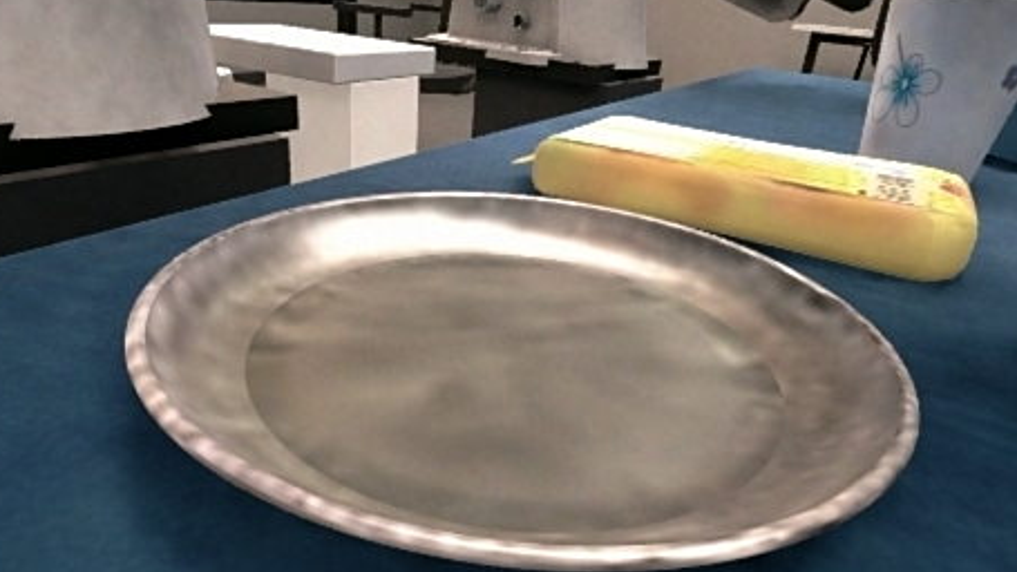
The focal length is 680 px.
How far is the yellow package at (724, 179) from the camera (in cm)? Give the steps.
Physical size ~ 13.5 cm
Edges: (545, 140), (976, 236)
Apparent size = sqrt((976 - 545)**2 + (236 - 140)**2) = 442 px
Distance = focal length * physical size / apparent size = 680 * 13.5 / 442 = 20.8 cm
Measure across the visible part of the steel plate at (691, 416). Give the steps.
Physical size ~ 12.3 cm
Edges: (125, 337), (918, 425)
Apparent size = sqrt((918 - 125)**2 + (425 - 337)**2) = 798 px
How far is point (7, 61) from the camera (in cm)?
21.9
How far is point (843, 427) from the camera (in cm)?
11.3
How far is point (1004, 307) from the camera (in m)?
0.19
